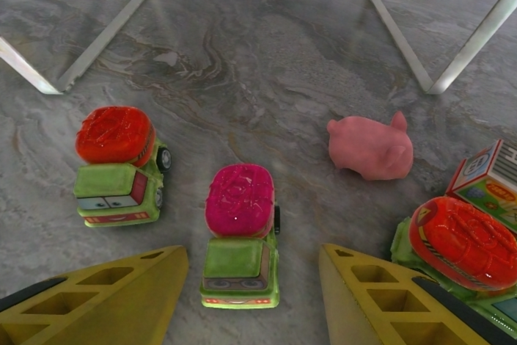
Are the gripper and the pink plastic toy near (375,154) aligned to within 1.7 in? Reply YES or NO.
NO
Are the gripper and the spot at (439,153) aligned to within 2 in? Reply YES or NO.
NO
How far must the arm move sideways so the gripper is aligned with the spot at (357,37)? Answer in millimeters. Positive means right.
90
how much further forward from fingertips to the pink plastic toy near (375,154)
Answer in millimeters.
26
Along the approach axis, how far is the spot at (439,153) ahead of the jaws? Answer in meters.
0.055
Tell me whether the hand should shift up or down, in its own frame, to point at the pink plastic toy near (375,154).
up
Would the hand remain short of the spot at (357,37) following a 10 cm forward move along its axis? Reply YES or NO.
YES
